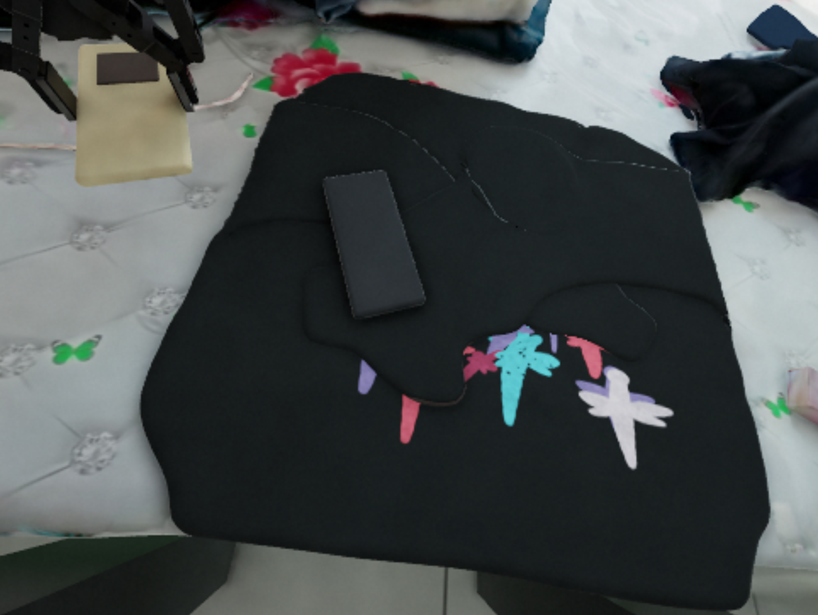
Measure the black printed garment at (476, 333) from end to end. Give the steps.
True size ≈ 56.3 cm
Edges: (188, 291), (741, 373)
Size in the image = √((741 − 188)² + (373 − 291)²) = 559 px
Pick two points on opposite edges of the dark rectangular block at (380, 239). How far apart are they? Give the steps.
True size ≈ 7.1 cm
Edges: (337, 250), (405, 234)
Size in the image = √((405 − 337)² + (250 − 234)²) = 70 px
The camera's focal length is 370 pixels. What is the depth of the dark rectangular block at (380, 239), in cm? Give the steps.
Depth = focal length × true size / size in the image = 370 × 7.1 / 70 = 37.5 cm
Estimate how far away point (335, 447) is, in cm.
30.2
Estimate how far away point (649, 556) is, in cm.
30.5
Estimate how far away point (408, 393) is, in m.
0.327
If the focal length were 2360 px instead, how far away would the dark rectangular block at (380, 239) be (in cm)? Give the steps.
Depth = focal length × true size / size in the image = 2360 × 7.1 / 70 = 239.4 cm
